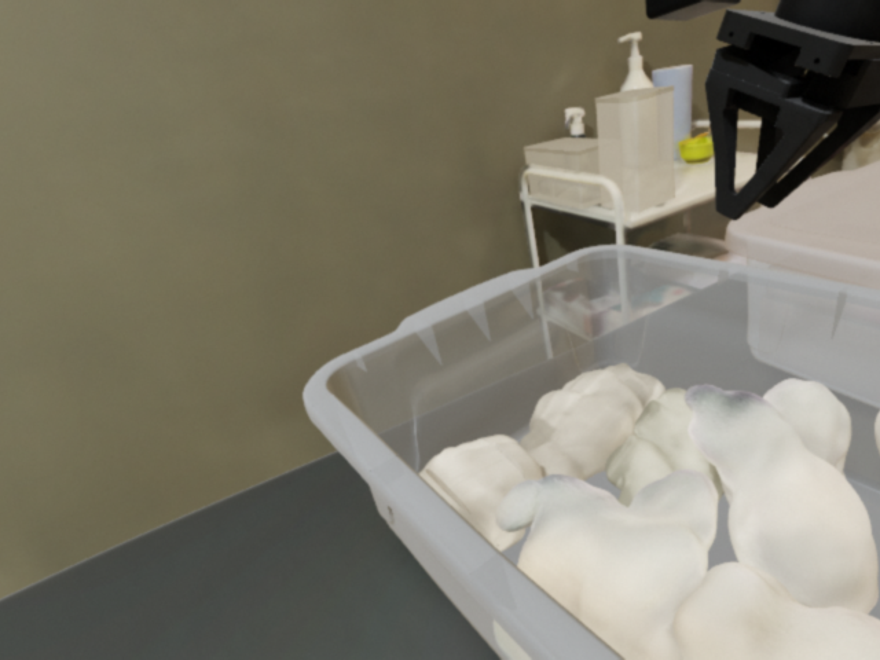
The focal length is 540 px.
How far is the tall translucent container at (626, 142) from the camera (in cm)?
101.5
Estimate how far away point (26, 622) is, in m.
0.340
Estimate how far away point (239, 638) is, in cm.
30.6
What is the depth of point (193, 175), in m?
0.955
